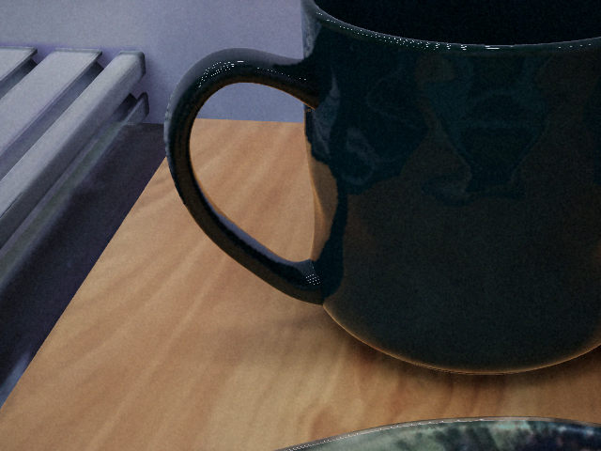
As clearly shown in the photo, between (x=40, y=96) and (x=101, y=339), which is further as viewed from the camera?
(x=40, y=96)

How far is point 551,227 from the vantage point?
251 mm

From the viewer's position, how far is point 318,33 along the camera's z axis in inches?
10.05

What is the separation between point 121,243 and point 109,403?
8.1 cm

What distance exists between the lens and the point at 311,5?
0.260 m

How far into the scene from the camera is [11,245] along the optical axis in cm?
38.7

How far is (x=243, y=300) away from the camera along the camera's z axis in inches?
12.36

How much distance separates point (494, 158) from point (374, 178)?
0.028 metres

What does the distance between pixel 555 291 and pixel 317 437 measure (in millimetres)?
63

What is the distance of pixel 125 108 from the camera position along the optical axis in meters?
0.498

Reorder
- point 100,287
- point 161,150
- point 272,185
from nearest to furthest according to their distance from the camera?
point 100,287
point 272,185
point 161,150

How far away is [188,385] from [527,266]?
0.086 meters

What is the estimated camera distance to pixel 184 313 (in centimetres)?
30.8

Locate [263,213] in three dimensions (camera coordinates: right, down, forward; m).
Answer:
(-0.012, -0.004, 0.360)

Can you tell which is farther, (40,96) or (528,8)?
(40,96)

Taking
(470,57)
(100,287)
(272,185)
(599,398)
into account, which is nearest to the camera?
(470,57)

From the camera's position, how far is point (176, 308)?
0.311m

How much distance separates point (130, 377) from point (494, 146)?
107 mm

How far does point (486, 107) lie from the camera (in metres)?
0.237

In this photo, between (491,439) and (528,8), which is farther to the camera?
(528,8)

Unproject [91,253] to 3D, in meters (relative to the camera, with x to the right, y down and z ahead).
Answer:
(-0.067, 0.009, 0.366)

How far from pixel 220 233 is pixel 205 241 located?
0.068 metres

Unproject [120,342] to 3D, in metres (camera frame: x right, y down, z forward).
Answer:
(-0.046, 0.030, 0.296)
